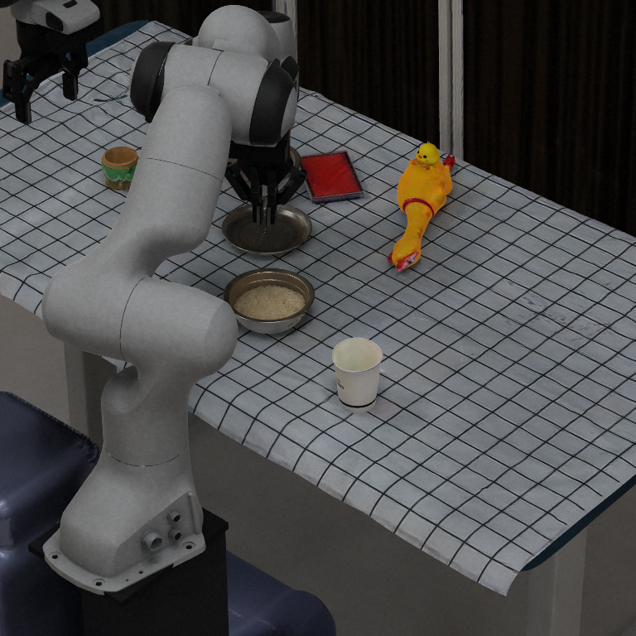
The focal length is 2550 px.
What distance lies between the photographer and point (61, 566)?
3.299 meters

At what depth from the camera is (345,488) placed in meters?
3.469

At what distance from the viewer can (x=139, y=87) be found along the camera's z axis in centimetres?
325.8

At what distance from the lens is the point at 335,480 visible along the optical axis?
3.480m

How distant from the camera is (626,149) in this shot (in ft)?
13.726

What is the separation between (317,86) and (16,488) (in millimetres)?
1590

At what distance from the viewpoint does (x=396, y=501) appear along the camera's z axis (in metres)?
3.428

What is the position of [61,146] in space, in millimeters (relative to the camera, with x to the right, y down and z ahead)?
(-416, -279, 4135)

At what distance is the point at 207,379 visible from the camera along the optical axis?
363.3cm

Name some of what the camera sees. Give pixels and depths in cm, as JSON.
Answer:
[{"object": "rubber chicken", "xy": [422, 184], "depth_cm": 393.3}, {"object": "white cup", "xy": [361, 381], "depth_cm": 352.8}, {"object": "metal bowl", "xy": [272, 275], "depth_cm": 377.4}, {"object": "red flat box", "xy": [329, 172], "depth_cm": 404.3}]

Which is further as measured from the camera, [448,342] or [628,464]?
[448,342]

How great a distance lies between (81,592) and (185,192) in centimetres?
62.5

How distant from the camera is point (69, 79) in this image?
367.5 centimetres

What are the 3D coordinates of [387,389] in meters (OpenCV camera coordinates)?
(0.099, 0.102, 3.615)

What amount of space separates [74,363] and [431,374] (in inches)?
37.89

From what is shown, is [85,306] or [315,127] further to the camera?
[315,127]

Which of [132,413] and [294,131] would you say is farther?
[294,131]

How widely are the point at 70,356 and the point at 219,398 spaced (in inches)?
33.46
